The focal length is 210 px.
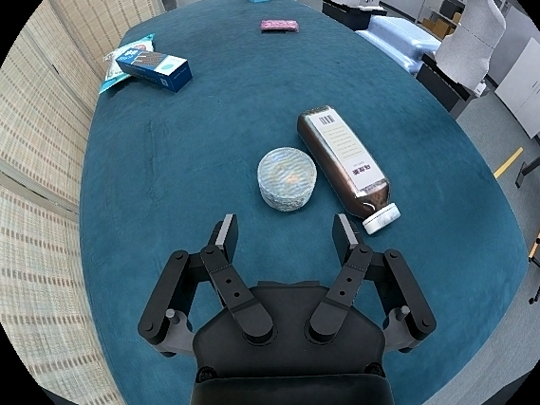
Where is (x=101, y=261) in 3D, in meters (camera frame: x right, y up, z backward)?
(-0.231, -0.082, -0.218)

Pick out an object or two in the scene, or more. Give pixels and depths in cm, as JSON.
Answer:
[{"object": "blue cookie box", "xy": [171, 66], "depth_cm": 29.0}, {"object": "round jar", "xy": [279, 206], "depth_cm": 22.0}, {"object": "brown bottle", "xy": [327, 130], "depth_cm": 22.5}]

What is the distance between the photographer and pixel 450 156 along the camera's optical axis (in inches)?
9.99

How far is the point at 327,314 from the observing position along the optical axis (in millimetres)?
74

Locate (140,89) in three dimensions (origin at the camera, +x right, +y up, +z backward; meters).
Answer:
(-0.277, 0.235, -0.346)

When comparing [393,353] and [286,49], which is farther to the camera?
[286,49]

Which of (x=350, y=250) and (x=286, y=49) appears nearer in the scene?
(x=350, y=250)

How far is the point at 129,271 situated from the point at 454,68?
74.5 centimetres

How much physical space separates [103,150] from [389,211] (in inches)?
17.29

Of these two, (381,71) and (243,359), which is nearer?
(243,359)

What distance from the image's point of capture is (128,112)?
320 mm

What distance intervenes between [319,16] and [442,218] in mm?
650

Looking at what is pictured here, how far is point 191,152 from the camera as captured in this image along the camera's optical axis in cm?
27.1

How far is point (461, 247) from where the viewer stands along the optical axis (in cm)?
20.1

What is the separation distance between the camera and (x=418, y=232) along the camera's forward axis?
0.215 metres

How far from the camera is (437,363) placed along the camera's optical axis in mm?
147

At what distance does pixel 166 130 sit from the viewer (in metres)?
0.291

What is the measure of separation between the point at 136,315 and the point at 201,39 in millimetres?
599
